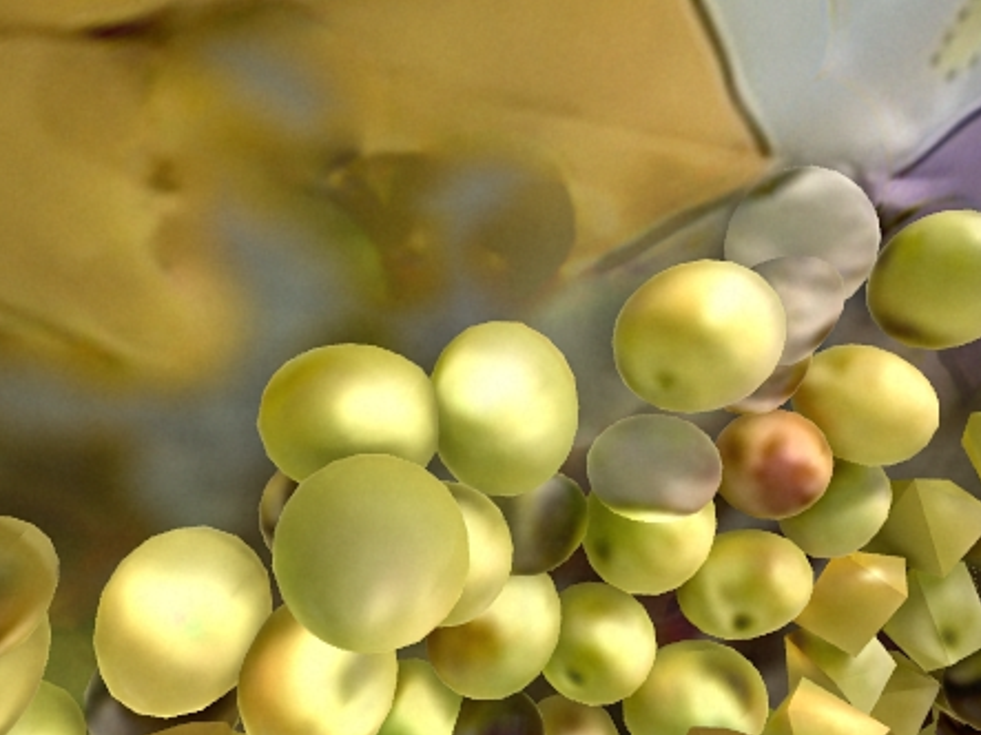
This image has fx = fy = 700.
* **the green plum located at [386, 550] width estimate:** 4 cm
